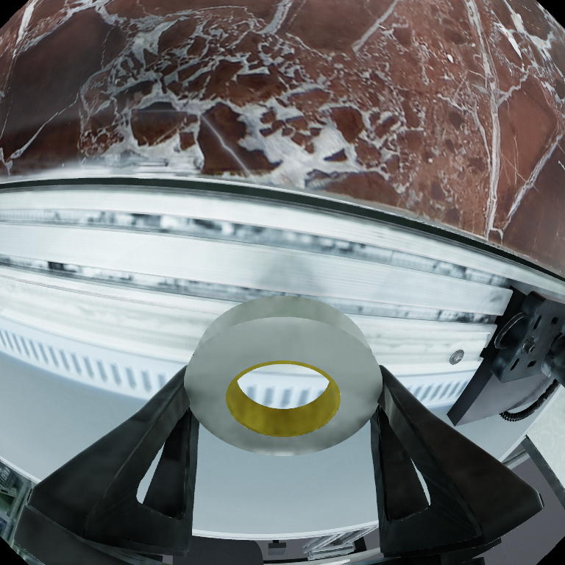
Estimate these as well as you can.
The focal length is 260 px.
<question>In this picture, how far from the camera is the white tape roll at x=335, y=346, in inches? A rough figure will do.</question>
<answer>around 3 inches</answer>
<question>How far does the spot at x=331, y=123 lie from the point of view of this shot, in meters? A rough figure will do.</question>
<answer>around 0.10 meters</answer>
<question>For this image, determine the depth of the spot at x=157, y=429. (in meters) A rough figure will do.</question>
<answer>around 0.06 meters</answer>
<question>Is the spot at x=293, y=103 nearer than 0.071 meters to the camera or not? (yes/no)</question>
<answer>no</answer>
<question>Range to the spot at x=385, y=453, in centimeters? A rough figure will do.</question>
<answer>around 8 centimeters</answer>
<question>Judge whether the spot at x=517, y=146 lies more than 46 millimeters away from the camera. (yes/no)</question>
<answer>yes</answer>
